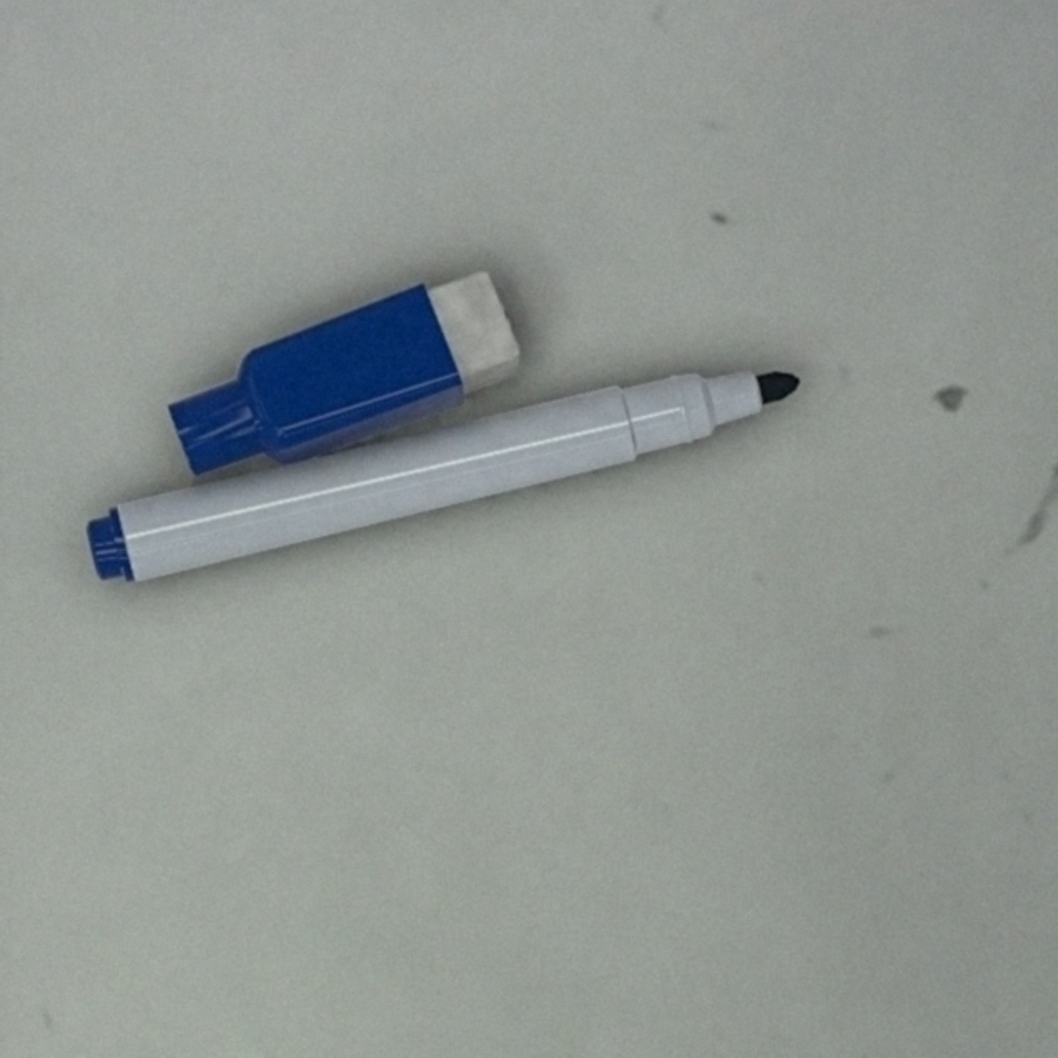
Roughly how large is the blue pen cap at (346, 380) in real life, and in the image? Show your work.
Real size ~ 4.1 cm
Endpoints: (181, 445), (507, 318)
Apparent size = sqrt((507 - 181)**2 + (445 - 318)**2) = 350 px
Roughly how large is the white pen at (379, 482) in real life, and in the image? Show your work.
Real size ~ 8.6 cm
Endpoints: (91, 551), (799, 382)
Apparent size = sqrt((799 - 91)**2 + (551 - 382)**2) = 728 px
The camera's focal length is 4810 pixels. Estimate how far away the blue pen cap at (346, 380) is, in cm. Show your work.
Depth = focal length * real size / apparent size = 4810 * 4.1 / 350 = 56.3 cm
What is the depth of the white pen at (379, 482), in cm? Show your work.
Depth = focal length * real size / apparent size = 4810 * 8.6 / 728 = 56.8 cm
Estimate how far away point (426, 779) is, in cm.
56.4
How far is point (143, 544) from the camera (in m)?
0.562
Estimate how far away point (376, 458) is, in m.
0.565
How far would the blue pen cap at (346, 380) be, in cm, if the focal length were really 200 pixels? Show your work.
Depth = focal length * real size / apparent size = 200 * 4.1 / 350 = 2.3 cm
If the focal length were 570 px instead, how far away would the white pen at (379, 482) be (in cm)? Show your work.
Depth = focal length * real size / apparent size = 570 * 8.6 / 728 = 6.7 cm
